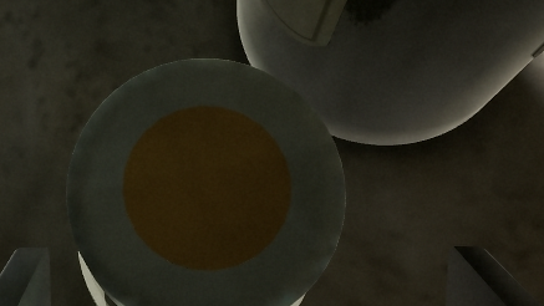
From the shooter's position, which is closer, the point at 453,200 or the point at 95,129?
the point at 95,129

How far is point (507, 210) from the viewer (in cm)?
26.1

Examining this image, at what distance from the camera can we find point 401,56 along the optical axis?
7.65 inches

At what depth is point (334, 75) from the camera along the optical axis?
8.52 inches

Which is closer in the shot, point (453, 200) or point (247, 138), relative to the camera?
point (247, 138)

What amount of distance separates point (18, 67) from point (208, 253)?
0.147 metres

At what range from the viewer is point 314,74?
22.2 centimetres

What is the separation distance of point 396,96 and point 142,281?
10.6cm

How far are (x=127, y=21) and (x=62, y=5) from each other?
0.020 m

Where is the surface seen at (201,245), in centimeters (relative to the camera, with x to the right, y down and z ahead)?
(-1.0, 1.3, 13.0)

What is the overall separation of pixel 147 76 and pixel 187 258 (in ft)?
0.094

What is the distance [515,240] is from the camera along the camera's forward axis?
259 millimetres

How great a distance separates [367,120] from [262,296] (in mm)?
113

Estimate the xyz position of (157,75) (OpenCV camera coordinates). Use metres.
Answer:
(-0.017, -0.012, 0.136)

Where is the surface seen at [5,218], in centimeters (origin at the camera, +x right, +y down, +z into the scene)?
(-7.4, 1.8, 24.4)

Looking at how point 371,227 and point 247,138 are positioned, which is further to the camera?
point 371,227

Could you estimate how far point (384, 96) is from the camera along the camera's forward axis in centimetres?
21.8

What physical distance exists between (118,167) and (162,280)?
0.059ft

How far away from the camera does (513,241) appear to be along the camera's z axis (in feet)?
0.848

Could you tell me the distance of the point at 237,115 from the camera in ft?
0.446

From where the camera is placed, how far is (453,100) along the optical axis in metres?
0.221
